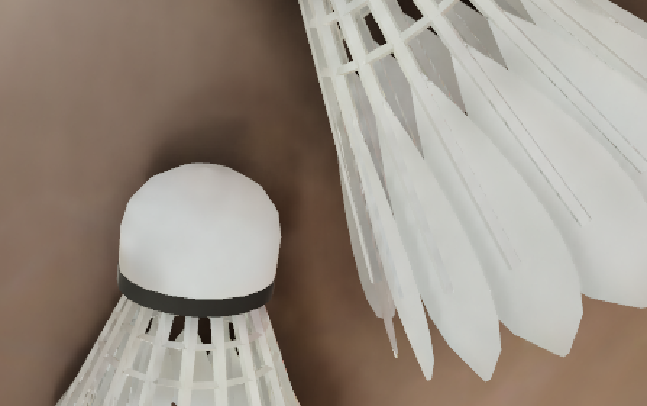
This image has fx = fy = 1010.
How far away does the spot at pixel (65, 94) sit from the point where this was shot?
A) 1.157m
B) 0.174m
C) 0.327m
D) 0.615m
B
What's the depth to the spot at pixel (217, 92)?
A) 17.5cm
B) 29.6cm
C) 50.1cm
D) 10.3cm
A
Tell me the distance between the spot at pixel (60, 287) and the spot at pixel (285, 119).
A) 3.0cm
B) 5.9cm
B
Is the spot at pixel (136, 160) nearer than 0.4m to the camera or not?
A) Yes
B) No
A
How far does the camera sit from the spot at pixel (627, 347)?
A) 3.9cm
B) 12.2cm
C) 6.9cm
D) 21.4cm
D
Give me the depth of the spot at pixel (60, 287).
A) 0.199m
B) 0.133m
A
